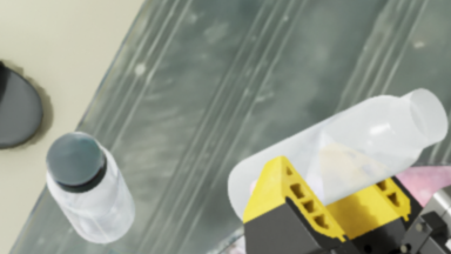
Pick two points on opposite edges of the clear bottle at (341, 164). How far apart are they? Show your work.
Real span ≈ 4.4 cm
Edges: (322, 121), (353, 192)
Span in the image = √((353 − 322)² + (192 − 121)²) = 77 px
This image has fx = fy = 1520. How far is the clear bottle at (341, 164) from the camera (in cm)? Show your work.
Distance from the camera = focal length × real span / span in the image = 1520 × 4.4 / 77 = 86.9 cm
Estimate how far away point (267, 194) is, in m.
0.855
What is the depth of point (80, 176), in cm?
93.7
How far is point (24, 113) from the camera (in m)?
1.519
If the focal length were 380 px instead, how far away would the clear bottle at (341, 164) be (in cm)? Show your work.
Distance from the camera = focal length × real span / span in the image = 380 × 4.4 / 77 = 21.7 cm
